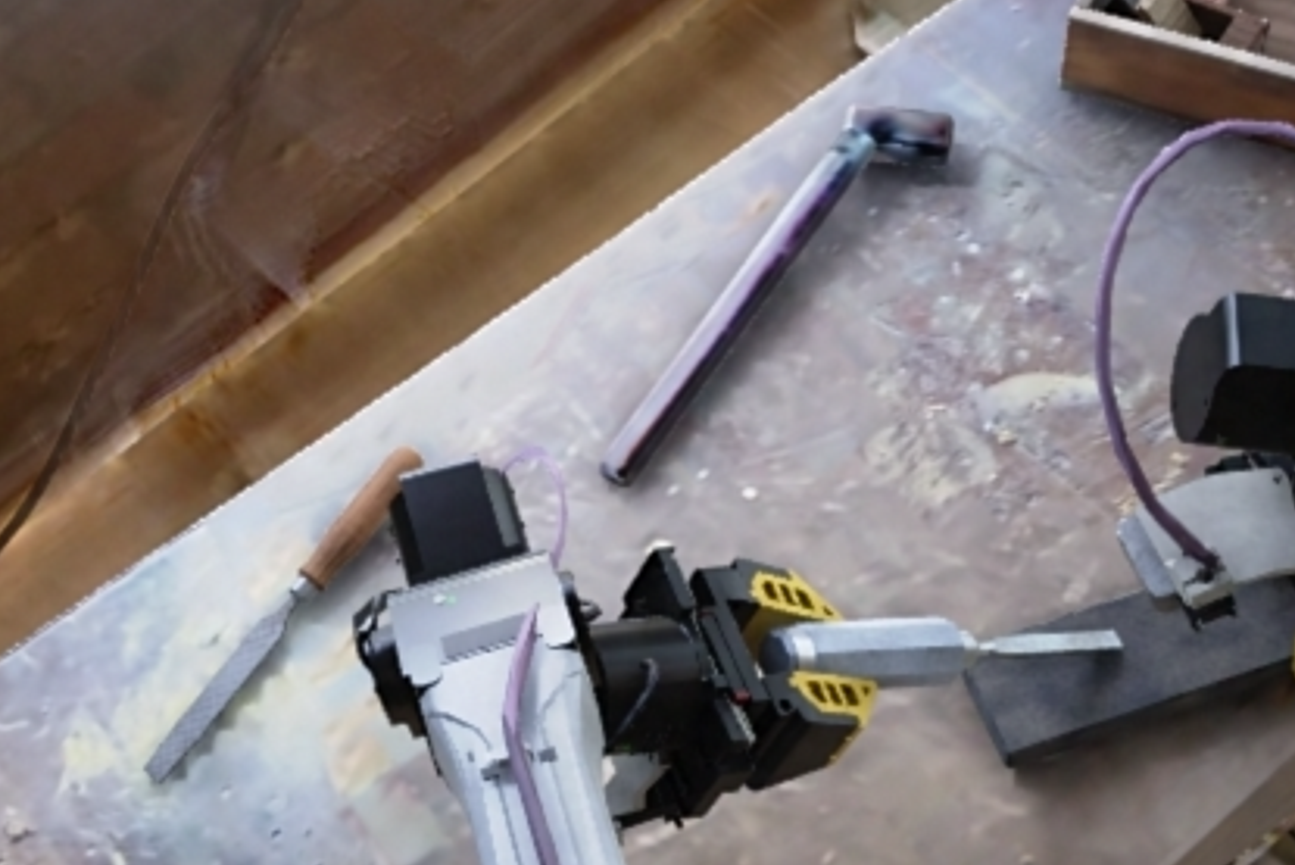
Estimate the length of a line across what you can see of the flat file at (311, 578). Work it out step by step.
Real span ≈ 22.3 cm
Opposite edges: (154, 777), (415, 449)
Span in pixels = sqrt((415 - 154)^2 + (777 - 449)^2) = 419 px
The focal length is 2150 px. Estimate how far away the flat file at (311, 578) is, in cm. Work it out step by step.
Depth = focal length * real span / span in pixels = 2150 * 22.3 / 419 = 114.4 cm
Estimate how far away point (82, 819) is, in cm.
112.0
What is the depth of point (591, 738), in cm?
78.4
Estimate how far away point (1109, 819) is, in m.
1.020
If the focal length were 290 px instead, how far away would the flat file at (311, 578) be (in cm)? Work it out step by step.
Depth = focal length * real span / span in pixels = 290 * 22.3 / 419 = 15.4 cm
